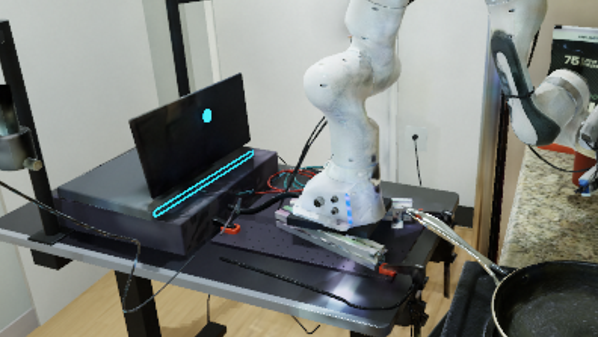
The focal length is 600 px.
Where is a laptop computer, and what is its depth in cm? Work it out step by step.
Position in the image: (192, 135)
Edge pixels: (88, 203), (246, 103)
Apparent span = √((246 - 88)² + (203 - 103)²) = 187 px
Physical span ≈ 45.5 cm
Depth = focal length × physical span / apparent span = 600 × 45.5 / 187 = 146.0 cm
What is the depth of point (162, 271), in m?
1.319
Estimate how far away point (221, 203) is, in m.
1.481
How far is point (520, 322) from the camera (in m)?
0.888
